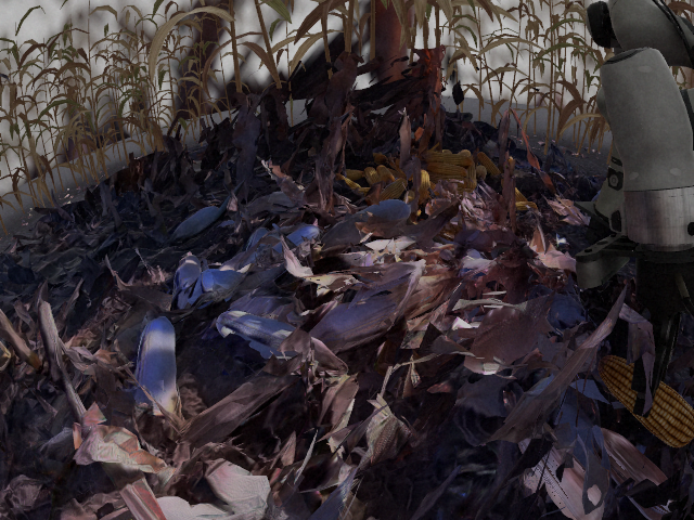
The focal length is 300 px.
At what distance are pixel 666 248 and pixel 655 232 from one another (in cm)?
2.2

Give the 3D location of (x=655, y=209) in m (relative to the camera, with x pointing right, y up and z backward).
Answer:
(0.252, 0.041, -0.150)

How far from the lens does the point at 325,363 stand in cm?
40.6

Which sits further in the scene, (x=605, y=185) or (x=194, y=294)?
(x=605, y=185)

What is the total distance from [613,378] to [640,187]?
211mm

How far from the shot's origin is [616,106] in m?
0.160

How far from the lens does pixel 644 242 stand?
6.58 inches

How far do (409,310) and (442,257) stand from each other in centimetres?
18.3

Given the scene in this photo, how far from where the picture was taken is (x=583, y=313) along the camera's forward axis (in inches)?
14.06

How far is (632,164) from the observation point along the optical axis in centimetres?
16.5

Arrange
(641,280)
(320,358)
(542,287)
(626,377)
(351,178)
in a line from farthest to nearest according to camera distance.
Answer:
(351,178) → (542,287) → (320,358) → (626,377) → (641,280)

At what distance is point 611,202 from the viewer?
619 millimetres

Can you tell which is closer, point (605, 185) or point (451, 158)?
point (605, 185)

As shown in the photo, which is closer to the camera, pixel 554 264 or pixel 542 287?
pixel 542 287

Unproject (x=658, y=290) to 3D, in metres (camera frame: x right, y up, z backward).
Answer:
(0.272, -0.027, -0.159)

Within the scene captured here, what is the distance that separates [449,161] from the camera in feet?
3.945

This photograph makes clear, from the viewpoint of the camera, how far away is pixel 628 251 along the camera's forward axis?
0.190 meters

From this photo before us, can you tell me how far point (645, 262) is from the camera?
0.173 m

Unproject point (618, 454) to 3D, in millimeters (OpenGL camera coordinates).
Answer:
(377, -270, -228)

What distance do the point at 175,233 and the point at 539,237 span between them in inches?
44.82

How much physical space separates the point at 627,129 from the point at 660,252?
0.113 m

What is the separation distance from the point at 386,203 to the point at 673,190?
0.559m

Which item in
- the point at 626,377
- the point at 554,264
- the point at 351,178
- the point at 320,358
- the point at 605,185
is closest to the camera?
the point at 626,377
